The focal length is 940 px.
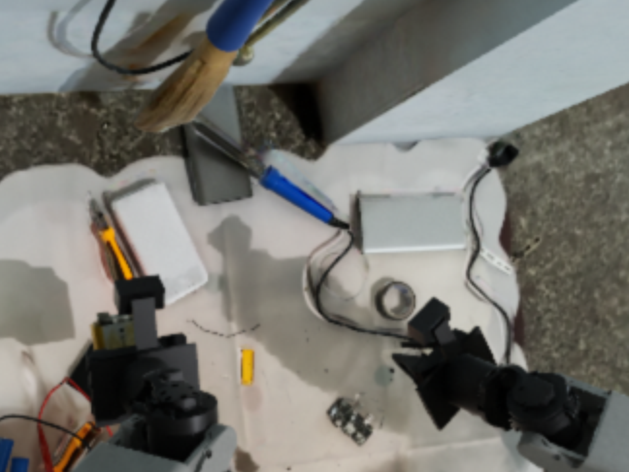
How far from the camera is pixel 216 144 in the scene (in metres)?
1.12

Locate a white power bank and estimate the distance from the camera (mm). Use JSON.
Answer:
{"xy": [183, 265], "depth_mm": 1095}

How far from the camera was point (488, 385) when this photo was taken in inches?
36.91

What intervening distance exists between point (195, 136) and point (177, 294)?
189 millimetres

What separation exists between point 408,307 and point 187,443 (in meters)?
0.51

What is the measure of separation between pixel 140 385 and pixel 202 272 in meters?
0.30

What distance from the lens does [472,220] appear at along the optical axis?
48.99 inches

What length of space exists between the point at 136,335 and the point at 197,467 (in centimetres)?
17.1

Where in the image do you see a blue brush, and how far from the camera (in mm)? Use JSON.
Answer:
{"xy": [226, 33], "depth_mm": 816}

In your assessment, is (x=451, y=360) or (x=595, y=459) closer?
(x=595, y=459)

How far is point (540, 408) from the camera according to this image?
889 mm

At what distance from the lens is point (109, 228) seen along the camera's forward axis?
107.0cm

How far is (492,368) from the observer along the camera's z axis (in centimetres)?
96.8

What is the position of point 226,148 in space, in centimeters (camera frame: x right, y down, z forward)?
(-10.5, -10.3, 112.3)

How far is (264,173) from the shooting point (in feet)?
3.74

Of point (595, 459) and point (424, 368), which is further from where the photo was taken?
point (424, 368)

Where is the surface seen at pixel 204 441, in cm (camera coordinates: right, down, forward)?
(-8.7, 16.3, 73.9)

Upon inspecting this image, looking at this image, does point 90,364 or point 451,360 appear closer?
point 90,364

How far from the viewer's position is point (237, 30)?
2.638 feet
